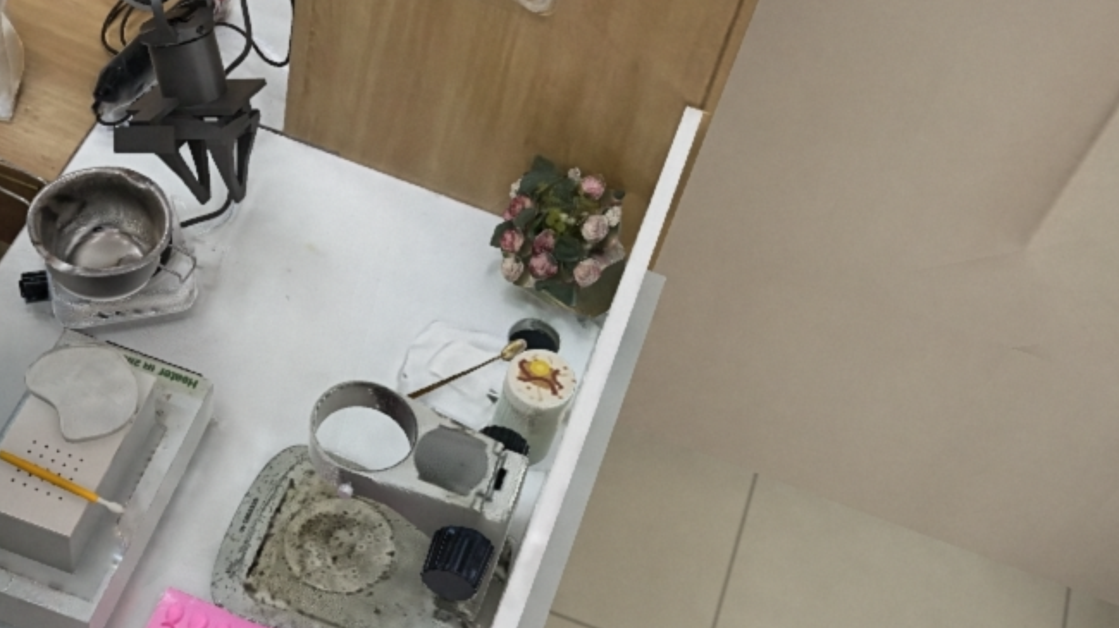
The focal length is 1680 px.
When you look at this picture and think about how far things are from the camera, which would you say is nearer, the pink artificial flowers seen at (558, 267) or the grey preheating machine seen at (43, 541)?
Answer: grey preheating machine
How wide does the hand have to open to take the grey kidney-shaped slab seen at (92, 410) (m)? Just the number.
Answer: 0.07
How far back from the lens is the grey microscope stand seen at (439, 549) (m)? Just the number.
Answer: 1.33
